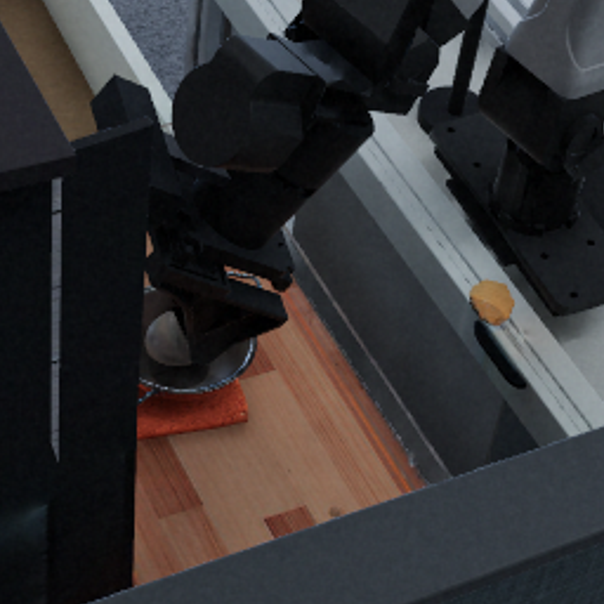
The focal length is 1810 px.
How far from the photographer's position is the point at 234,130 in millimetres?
987

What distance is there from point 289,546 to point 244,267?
1.010ft

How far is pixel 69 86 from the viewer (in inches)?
60.12

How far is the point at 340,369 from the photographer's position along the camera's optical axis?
122.0 centimetres

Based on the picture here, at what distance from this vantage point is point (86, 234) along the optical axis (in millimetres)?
857

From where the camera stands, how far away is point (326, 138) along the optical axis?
104.2 centimetres

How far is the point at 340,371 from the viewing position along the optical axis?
121.9 cm

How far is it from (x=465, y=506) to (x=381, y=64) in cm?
28.7

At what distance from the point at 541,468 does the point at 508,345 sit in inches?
15.72

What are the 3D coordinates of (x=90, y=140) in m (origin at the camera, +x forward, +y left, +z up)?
(0.818, 0.093, 0.072)

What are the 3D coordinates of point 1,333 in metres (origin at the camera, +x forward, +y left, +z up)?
(0.872, 0.142, -0.015)

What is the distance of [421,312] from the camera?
155.7cm

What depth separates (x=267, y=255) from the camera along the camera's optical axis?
3.627 ft

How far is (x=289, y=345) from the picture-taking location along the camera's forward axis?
1229 millimetres

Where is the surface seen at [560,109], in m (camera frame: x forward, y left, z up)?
(1.190, -0.170, 0.127)

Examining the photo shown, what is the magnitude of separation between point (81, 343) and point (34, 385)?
0.032 metres
